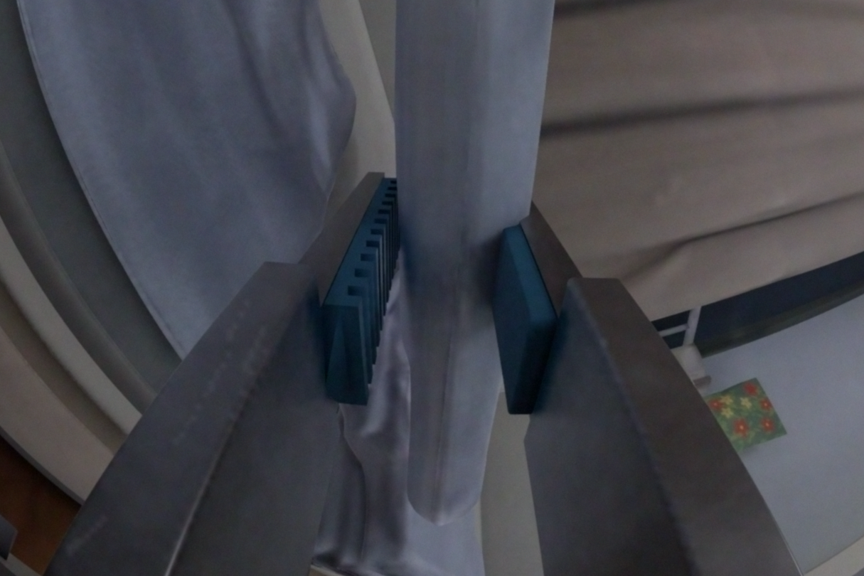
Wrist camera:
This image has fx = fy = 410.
**Question:** Should the TCP slide left or right to align with the pale cloth at column 174, row 22?
**Answer:** To bring the tool in line with the pale cloth at column 174, row 22, nudge it left.

**Question:** What's the remaining forward stroke to the pale cloth at column 174, row 22?
**Answer:** The remaining forward travel before the fingers are even with the pale cloth at column 174, row 22 is 2.5 inches.

**Question:** My camera shows the pale cloth at column 174, row 22; should I move up or down in this frame to point straight at it?
**Answer:** To point right at the pale cloth at column 174, row 22, the image-frame shift for the gripper is up.

